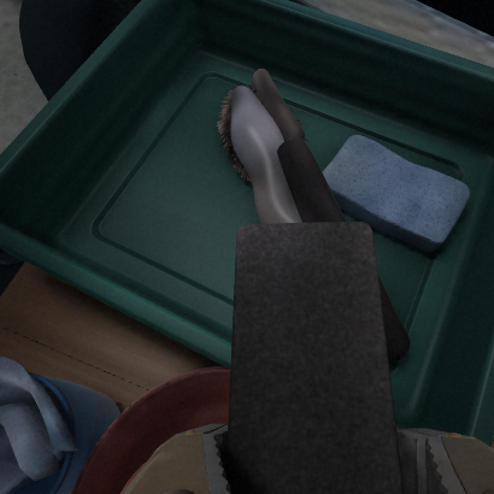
Question: Do we move right or left to line up with the light blue block at (386, 186)?
Answer: Right

Question: Work out how much the end effector should move sideways and vertically to point at the scrubbing brush at (292, 186).
Answer: 0.5 cm left, 11.1 cm up

Question: The scrubbing brush at (292, 186): how far in front of the fingers, along the direction the hand points?
Answer: 11.7 cm

Question: In the image, to point at the light blue block at (386, 186), up or down for the end effector?
Answer: Up

